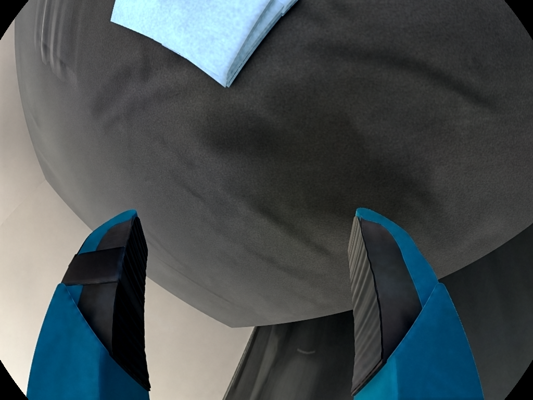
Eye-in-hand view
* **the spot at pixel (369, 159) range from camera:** 155 mm.
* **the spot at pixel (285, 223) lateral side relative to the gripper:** Right.
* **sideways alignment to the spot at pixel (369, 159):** 91 mm to the right.
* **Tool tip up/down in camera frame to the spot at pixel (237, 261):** Down.
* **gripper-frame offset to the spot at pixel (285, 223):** 30 mm to the right, 64 mm down and 108 mm forward.
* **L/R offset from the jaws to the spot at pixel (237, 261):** 36 mm to the left.
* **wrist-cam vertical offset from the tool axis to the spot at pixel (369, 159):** 21 mm up.
